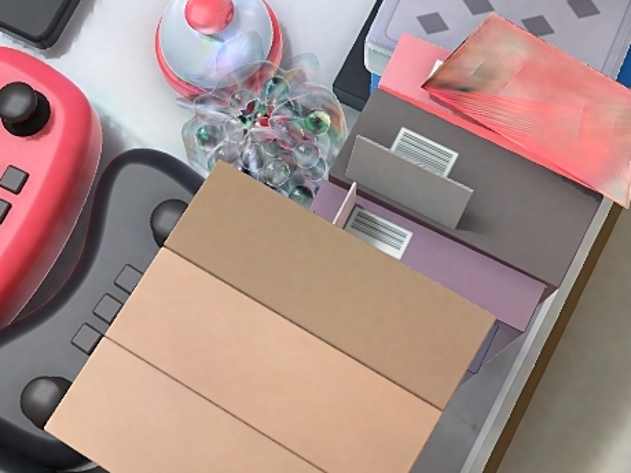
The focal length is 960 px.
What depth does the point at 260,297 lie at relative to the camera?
220 mm

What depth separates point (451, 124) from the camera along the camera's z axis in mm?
360

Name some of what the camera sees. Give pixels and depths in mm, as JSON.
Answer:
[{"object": "wooden block", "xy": [138, 406], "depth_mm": 213}]

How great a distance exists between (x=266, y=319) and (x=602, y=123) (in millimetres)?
176

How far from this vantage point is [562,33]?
397 millimetres

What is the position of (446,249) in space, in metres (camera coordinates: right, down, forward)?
(0.048, 0.005, 0.351)

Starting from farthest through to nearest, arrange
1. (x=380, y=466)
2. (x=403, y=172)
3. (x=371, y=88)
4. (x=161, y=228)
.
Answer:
(x=371, y=88) → (x=161, y=228) → (x=403, y=172) → (x=380, y=466)

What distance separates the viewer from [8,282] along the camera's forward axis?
42.8 centimetres

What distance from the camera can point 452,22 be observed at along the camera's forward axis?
0.399 metres

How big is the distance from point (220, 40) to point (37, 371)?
0.577 feet

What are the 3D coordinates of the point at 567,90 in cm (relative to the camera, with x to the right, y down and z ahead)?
(8.9, -5.2, 34.3)

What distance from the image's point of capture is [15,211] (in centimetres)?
43.1

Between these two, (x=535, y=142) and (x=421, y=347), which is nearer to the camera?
(x=421, y=347)

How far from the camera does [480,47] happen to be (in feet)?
1.159

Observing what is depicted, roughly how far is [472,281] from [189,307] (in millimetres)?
154

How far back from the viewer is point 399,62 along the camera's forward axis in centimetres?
36.6

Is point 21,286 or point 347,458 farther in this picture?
point 21,286

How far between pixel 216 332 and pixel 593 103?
7.27 inches
